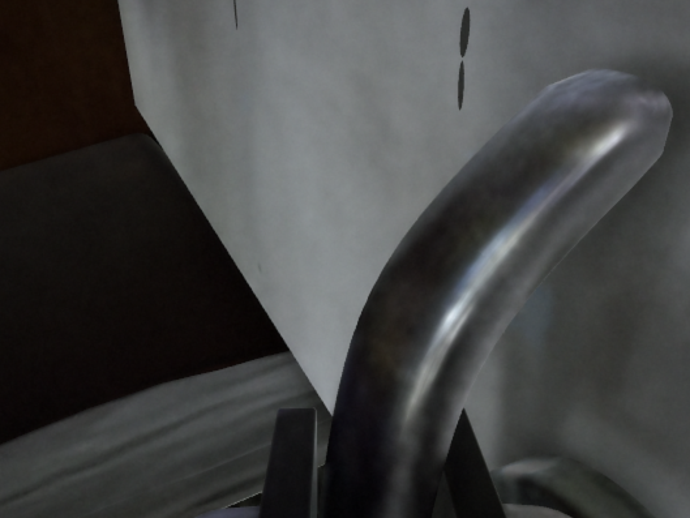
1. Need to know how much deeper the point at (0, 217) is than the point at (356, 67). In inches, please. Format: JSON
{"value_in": 20.1}
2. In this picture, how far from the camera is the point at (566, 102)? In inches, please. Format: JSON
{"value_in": 3.6}
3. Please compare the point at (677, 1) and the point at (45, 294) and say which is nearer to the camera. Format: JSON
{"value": "point at (677, 1)"}
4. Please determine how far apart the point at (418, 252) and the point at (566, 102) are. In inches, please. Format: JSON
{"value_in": 1.2}
